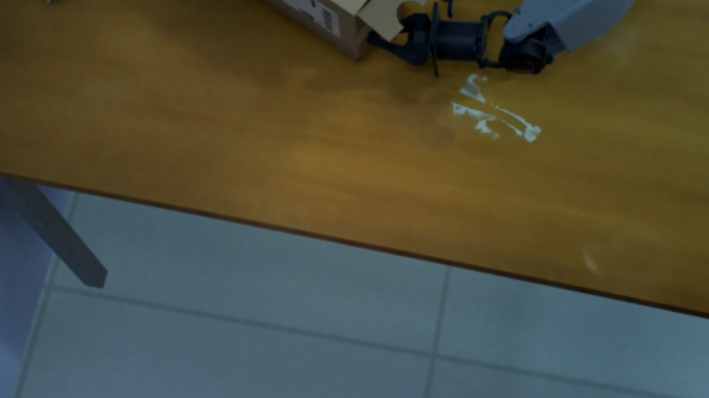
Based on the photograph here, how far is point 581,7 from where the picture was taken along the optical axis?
5.000 feet

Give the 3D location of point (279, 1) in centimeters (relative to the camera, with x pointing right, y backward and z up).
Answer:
(-11.1, -169.2, 29.0)

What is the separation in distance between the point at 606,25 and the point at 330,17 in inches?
15.08

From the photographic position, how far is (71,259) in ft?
7.206

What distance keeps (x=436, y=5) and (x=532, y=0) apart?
0.427 feet

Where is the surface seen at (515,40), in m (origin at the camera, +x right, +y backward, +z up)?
(0.219, -1.555, 0.215)

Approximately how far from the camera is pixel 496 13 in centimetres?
159.9

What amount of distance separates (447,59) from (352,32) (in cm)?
13.9

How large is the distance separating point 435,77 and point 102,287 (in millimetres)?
1022

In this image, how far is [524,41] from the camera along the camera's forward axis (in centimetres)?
156.1

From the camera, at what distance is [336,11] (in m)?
1.583

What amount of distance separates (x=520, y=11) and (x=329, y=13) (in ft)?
0.870

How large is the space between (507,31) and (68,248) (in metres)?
0.981

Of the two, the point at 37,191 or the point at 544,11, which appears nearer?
the point at 544,11

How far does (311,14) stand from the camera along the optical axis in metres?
1.654

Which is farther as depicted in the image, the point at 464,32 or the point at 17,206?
the point at 17,206

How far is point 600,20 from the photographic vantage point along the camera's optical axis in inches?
61.53

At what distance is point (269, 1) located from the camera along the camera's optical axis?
67.58 inches

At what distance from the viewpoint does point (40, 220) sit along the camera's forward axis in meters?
1.977

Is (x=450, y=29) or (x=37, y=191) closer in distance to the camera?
(x=450, y=29)

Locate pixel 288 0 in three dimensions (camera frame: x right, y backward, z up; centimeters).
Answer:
(-9.5, -166.5, 28.7)
